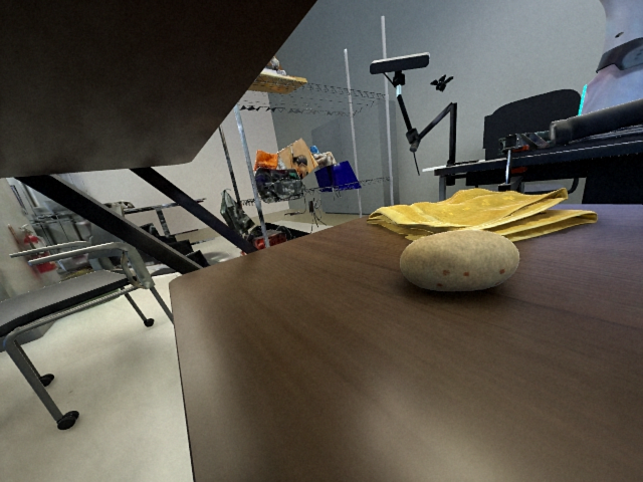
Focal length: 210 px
The beige potato at pixel (x=430, y=261) and the chair at pixel (x=61, y=299) are 1.343 m apart.
Going straight from the yellow towel at pixel (x=480, y=215) to the dark grey cylinder at pixel (x=630, y=115) covers 0.482 m.
The dark grey cylinder at pixel (x=630, y=115) sits 0.391 m from the camera.
Of point (x=629, y=410) and point (x=581, y=328), the more distant from the viewpoint is point (x=581, y=328).
Measured from the camera, the chair at pixel (x=61, y=299) is 0.839 m away.
Looking at the beige potato at pixel (x=430, y=261) and point (x=513, y=122), what sits nearer the lens is the beige potato at pixel (x=430, y=261).
The direct distance between point (x=629, y=410) and point (x=177, y=344) works out to 0.184 m.
